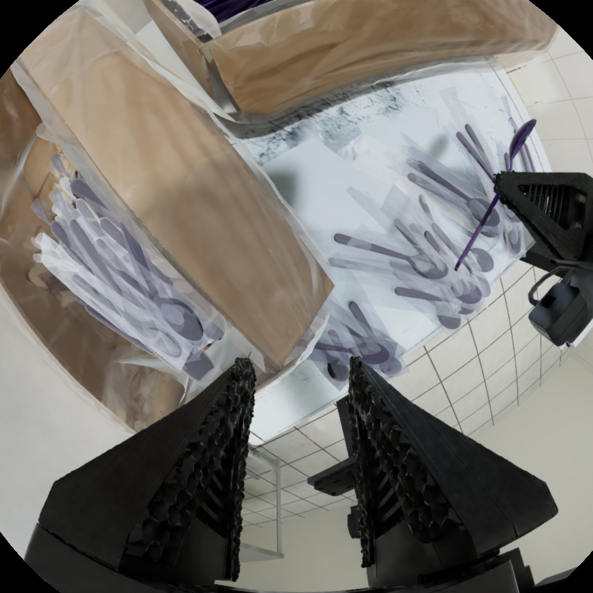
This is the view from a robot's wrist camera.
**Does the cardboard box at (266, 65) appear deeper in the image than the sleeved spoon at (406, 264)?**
no

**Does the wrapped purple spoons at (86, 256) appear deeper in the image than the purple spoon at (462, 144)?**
no

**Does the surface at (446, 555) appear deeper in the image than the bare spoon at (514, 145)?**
no

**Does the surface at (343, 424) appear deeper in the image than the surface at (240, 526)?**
yes

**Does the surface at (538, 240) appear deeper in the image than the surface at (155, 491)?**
yes

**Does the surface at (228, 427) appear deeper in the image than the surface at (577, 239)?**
no

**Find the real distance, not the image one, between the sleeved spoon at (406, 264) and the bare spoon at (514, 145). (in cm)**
18.7

